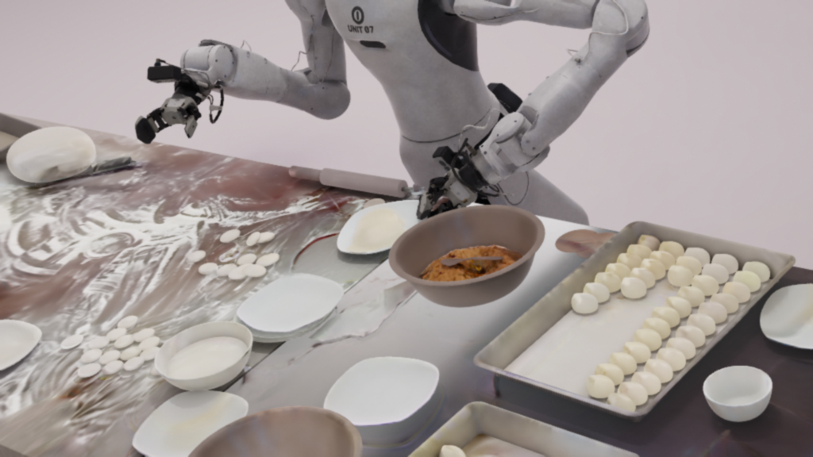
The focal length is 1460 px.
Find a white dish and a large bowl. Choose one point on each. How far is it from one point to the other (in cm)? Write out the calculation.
White dish: at (214, 364), depth ≈ 258.2 cm
Large bowl: at (523, 240), depth ≈ 272.4 cm
Gap in the image plane ≈ 60.1 cm
Depth gap = 272.4 - 258.2 = 14.2 cm
Total distance = sqrt(gap in the image plane^2 + depth gap^2) = sqrt(60.1^2 + 14.2^2) = 61.8 cm
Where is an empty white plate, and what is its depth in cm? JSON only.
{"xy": [403, 388], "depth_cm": 244.4}
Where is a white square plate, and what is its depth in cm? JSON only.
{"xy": [345, 241], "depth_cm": 291.5}
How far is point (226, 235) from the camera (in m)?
3.059
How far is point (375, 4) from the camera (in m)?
2.993
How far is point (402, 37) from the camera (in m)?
3.006
